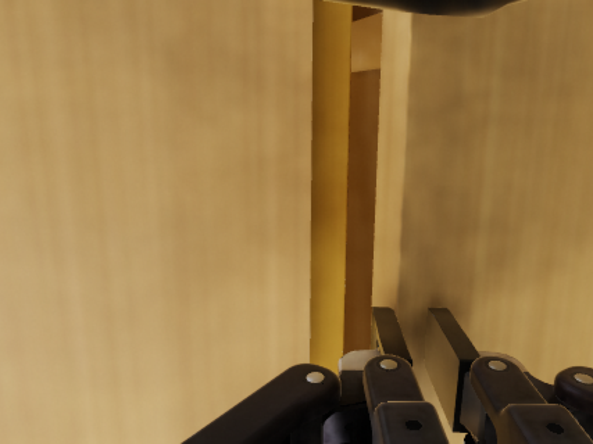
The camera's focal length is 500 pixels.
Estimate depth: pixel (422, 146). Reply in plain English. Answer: From the viewpoint of this photo, pixel (422, 146) is 15.0cm away.
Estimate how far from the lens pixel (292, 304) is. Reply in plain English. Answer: The range from the camera to pixel (292, 304) is 18.5cm.
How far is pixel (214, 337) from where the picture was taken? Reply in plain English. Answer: Seen from the camera, pixel (214, 337) lies at a depth of 17.7cm.
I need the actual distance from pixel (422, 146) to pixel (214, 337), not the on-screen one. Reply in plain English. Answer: The vector from pixel (422, 146) to pixel (214, 337) has a length of 9.7cm.
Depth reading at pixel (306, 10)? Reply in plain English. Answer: The distance between the lens and pixel (306, 10) is 16.3cm.
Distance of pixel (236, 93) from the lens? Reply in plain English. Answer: In camera coordinates, pixel (236, 93) has a depth of 16.1cm.
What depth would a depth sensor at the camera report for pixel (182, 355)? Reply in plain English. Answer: The camera depth at pixel (182, 355) is 17.4cm.
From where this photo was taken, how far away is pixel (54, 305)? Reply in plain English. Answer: Measured from the camera, pixel (54, 305) is 15.6cm away.
